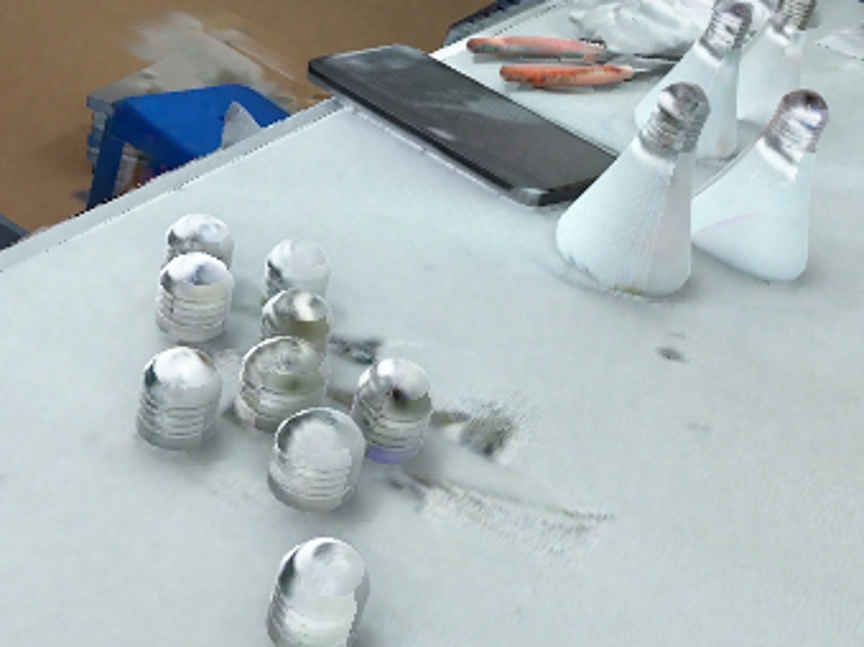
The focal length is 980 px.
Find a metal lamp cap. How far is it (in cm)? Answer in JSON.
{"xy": [340, 576], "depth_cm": 26.0}
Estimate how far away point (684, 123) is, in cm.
45.8
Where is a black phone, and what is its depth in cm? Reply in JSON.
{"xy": [533, 159], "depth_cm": 55.5}
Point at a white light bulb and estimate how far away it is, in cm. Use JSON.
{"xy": [653, 258], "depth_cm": 47.5}
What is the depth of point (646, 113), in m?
0.663
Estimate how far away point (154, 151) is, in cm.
170.9
